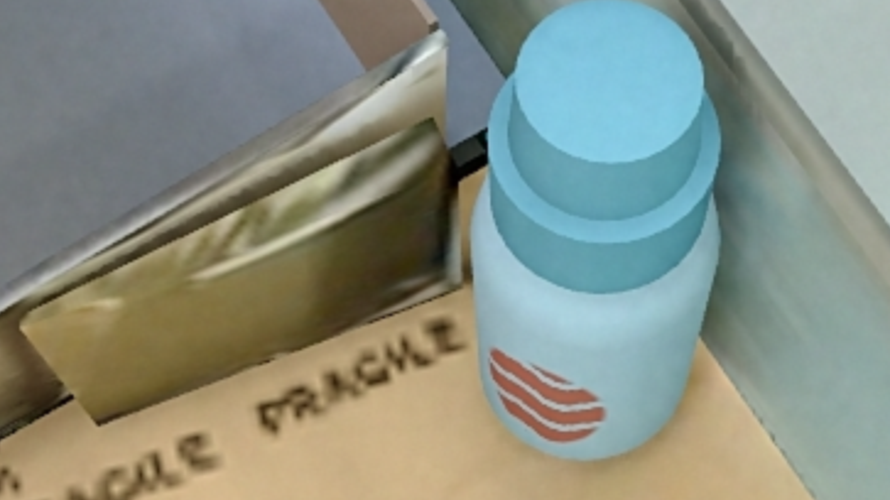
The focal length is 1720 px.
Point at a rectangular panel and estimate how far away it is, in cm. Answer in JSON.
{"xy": [383, 207], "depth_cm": 49.6}
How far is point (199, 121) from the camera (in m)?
0.60
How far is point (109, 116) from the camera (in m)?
0.60
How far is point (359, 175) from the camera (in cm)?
49.1
